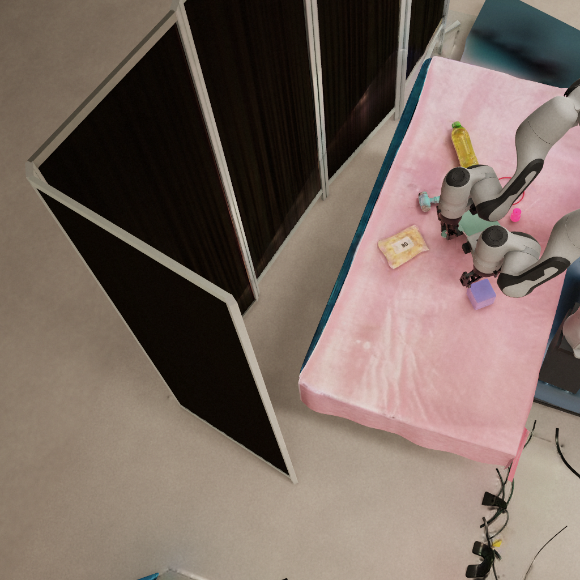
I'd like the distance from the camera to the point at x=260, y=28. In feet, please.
Close to 8.3ft.
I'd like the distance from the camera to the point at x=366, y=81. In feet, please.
Close to 11.4ft.
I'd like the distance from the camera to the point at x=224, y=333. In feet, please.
Close to 6.6ft.
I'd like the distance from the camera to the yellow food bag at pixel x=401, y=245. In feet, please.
Close to 9.4ft.
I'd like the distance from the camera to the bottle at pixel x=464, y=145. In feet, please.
Close to 9.8ft.
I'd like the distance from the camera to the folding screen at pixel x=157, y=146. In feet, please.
Close to 7.7ft.
